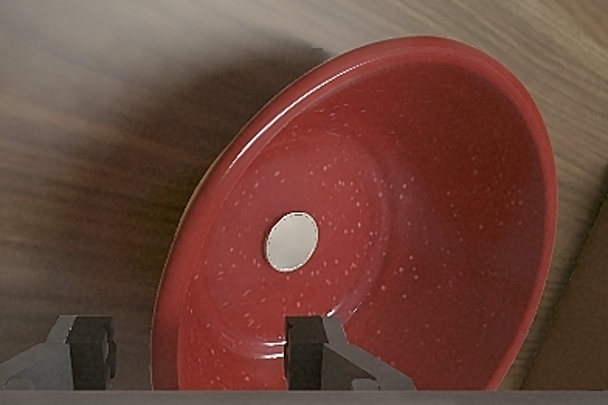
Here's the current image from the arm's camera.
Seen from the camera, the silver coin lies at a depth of 24 cm.
